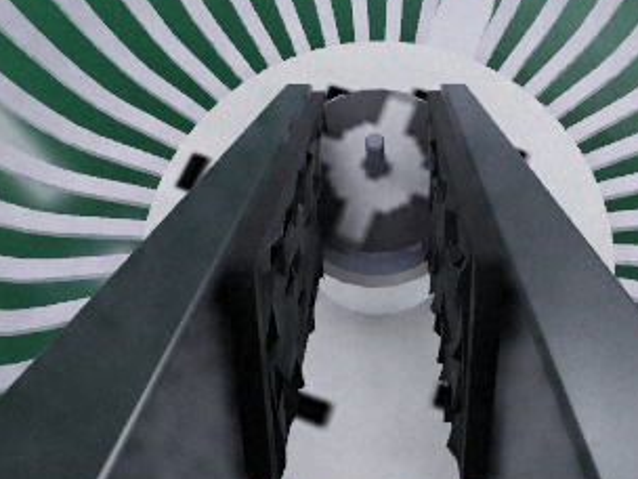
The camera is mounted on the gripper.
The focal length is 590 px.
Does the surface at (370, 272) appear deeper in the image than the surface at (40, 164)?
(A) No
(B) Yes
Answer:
A
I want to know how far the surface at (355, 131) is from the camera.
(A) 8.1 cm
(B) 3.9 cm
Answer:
A
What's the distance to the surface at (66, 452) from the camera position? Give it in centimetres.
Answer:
2.8 cm
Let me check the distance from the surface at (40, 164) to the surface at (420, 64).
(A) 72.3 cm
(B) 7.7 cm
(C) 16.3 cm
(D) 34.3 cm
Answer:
B
